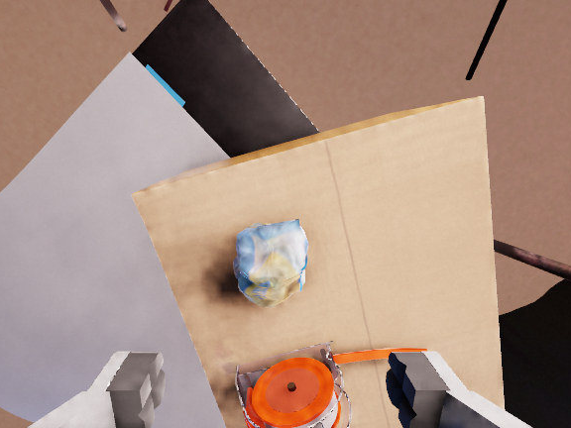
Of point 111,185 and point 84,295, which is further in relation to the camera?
point 84,295

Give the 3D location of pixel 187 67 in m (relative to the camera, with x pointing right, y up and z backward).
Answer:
(-0.094, 0.139, -0.272)

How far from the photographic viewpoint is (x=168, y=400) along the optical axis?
0.374 meters

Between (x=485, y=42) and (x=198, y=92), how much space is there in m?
0.986

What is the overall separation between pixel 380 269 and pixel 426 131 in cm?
9.2

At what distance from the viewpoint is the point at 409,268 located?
0.663ft

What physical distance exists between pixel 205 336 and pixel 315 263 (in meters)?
0.095

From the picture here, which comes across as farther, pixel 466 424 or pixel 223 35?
pixel 223 35

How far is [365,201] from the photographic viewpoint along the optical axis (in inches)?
7.35

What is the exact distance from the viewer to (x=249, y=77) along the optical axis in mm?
278

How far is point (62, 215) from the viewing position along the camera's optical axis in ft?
0.983

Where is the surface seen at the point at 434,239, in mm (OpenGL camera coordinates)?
(97, -17, -197)

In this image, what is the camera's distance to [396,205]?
18.9 centimetres

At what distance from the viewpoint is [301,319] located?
207 millimetres

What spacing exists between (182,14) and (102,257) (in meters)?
0.263

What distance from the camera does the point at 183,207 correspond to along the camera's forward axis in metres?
0.178

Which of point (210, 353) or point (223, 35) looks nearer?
point (210, 353)
